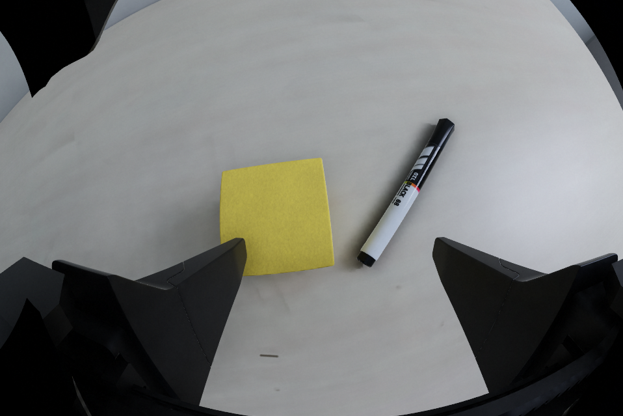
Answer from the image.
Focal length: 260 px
remaining gripper advance to the yellow cube at x=281, y=191 (inches)	1.3
the yellow cube at x=281, y=191 lateral side relative to the gripper	left
the spot at pixel x=375, y=165 left-right relation to gripper	right
lateral move to align with the spot at pixel x=233, y=352 (inches)	left 3.2
